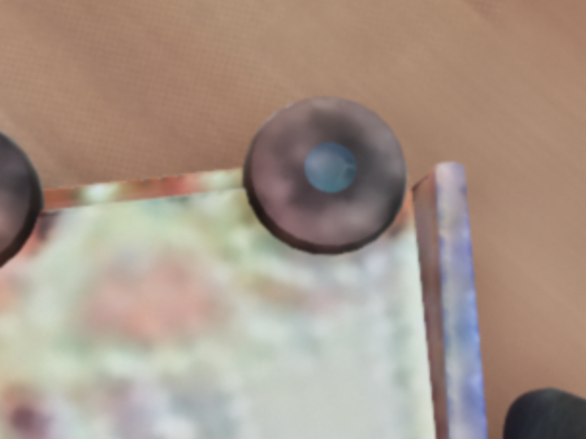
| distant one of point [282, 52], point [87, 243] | point [282, 52] |
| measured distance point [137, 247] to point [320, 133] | 1 inch |
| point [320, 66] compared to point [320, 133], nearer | point [320, 133] |
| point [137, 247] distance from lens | 3 inches |
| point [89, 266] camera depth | 3 inches |
